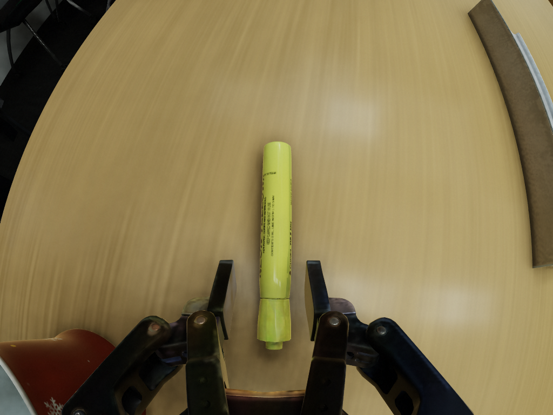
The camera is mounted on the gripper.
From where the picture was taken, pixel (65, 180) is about 18.6 centimeters away.
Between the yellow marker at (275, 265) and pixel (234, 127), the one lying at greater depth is pixel (234, 127).
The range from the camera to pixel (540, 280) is 15.4 centimeters.
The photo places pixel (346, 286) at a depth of 16.2 centimeters.
